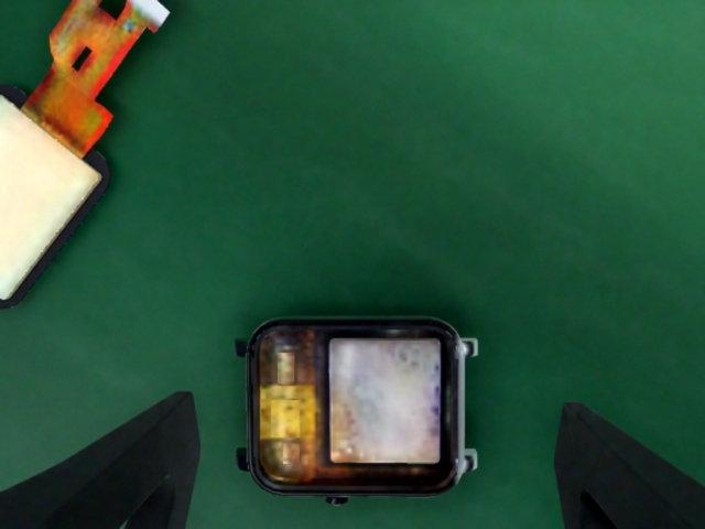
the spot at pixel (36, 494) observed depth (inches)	2.9
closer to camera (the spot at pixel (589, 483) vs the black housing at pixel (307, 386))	spot at pixel (589, 483)
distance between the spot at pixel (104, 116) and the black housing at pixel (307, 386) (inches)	2.9
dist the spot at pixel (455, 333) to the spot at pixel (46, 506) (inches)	3.3
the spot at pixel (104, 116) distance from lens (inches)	5.5
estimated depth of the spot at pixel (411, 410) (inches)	5.4
